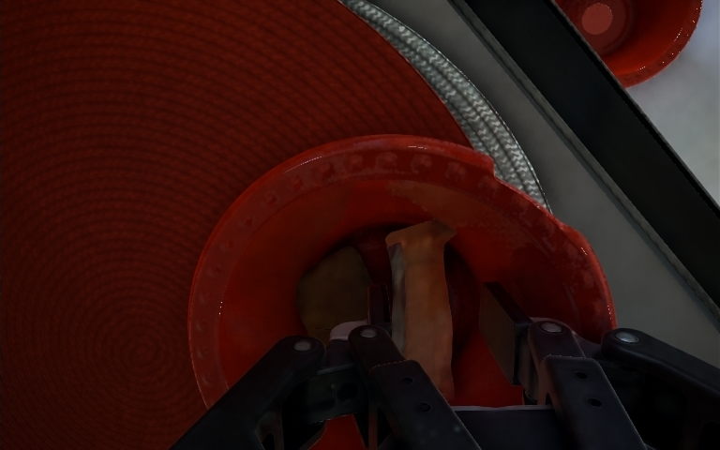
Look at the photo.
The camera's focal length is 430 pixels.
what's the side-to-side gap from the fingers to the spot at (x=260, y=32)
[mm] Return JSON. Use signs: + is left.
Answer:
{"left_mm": 69}
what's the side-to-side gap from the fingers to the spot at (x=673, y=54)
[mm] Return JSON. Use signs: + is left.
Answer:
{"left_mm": -270}
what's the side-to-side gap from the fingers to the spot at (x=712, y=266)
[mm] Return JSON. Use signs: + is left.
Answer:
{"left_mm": -135}
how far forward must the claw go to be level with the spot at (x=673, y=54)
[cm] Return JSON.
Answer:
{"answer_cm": 27.0}
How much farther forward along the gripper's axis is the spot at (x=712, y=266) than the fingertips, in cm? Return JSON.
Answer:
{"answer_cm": 2.8}
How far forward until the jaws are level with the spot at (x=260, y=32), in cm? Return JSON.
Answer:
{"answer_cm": 3.4}
